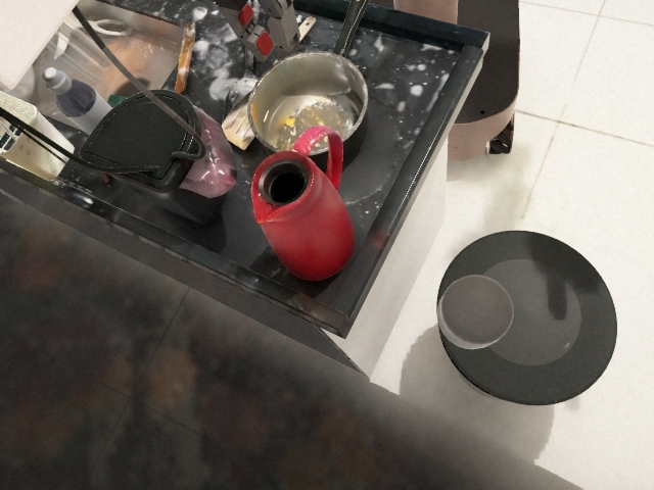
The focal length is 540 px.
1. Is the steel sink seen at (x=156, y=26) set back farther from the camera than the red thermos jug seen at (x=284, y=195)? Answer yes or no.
Yes.
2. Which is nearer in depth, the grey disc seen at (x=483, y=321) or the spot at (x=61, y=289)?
The grey disc seen at (x=483, y=321).
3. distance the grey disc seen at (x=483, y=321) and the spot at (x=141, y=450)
1.36 metres.
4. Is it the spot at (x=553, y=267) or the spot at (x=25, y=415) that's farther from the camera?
The spot at (x=25, y=415).
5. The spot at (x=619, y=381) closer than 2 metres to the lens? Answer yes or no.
Yes.
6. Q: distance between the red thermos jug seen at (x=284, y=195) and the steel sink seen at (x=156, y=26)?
0.61 metres.
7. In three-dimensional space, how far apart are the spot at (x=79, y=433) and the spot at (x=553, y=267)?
1.37 metres.
